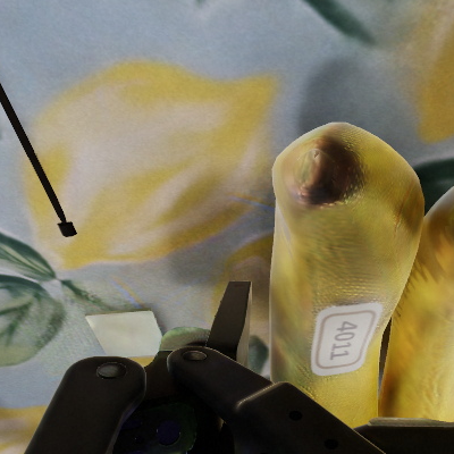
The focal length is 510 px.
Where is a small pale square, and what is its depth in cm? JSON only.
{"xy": [126, 324], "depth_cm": 18.2}
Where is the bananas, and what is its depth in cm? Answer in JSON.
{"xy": [360, 221], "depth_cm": 8.7}
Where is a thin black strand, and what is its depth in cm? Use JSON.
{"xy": [3, 99], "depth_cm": 13.2}
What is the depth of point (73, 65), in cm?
12.6
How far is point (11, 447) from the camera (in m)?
0.237
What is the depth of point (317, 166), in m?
0.081
